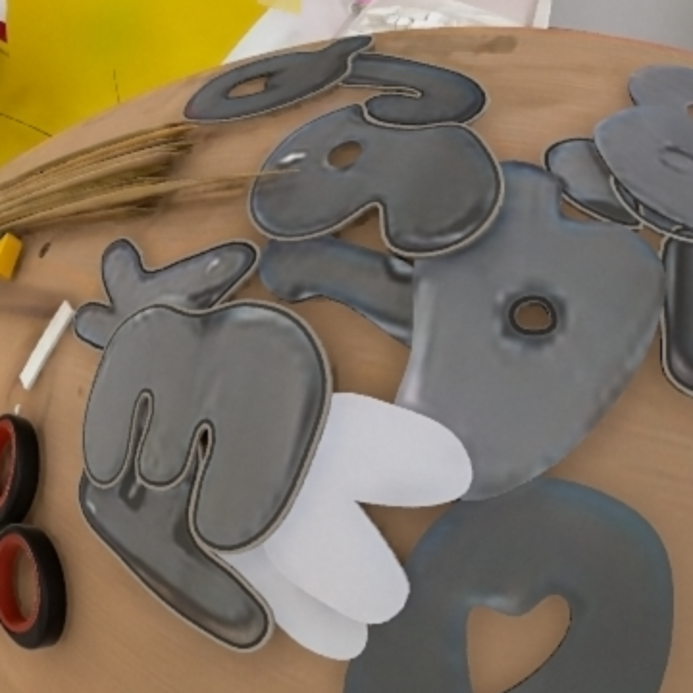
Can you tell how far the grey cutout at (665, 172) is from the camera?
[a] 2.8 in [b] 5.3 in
a
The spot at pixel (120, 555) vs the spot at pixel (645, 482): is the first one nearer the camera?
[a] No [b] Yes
a
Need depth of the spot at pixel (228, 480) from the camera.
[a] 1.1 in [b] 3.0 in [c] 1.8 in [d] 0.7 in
b
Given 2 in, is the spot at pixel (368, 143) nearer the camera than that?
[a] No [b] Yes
a
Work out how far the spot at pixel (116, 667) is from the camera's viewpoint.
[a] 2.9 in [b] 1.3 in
a
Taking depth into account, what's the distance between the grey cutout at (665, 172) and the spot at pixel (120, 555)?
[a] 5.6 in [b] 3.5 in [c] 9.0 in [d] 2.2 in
a
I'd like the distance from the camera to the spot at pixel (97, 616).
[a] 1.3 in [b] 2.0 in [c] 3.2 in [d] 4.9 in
c
